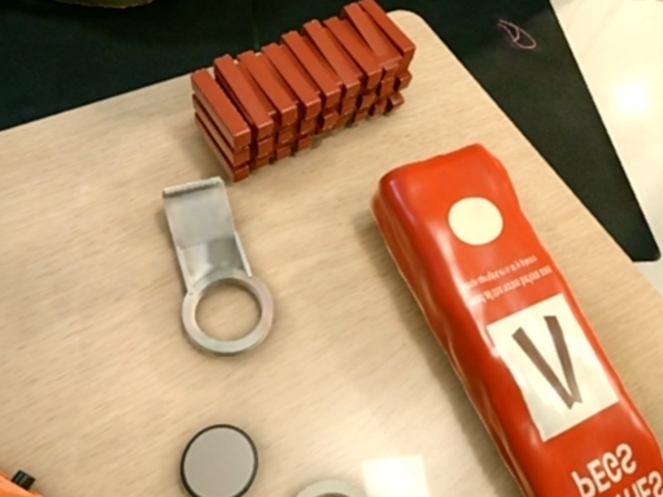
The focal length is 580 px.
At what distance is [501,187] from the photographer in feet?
1.460

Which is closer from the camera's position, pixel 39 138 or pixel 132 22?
pixel 39 138

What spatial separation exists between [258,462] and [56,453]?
13.0 cm

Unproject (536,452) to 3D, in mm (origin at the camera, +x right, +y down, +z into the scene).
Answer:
(133, 132, 374)

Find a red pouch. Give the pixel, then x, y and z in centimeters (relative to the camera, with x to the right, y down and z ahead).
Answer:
(553,439), at (14.6, 12.6, 38.0)

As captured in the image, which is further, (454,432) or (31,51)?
(31,51)

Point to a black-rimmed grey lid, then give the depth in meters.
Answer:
(223,463), 0.381 meters

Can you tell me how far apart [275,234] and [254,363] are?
0.360 ft

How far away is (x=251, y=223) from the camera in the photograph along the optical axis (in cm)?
47.9

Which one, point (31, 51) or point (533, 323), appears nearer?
point (533, 323)

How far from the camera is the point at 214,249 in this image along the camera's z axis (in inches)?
17.94

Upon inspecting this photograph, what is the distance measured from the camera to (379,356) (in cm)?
44.1

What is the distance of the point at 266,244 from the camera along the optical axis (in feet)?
1.550

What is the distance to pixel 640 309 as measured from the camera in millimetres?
492

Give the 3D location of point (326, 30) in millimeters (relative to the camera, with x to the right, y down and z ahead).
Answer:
(-4, -186, 487)

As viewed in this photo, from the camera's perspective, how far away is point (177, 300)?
440 millimetres

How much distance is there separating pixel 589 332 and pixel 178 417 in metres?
0.297

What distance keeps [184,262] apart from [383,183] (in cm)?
16.4

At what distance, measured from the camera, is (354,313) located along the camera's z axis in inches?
17.91
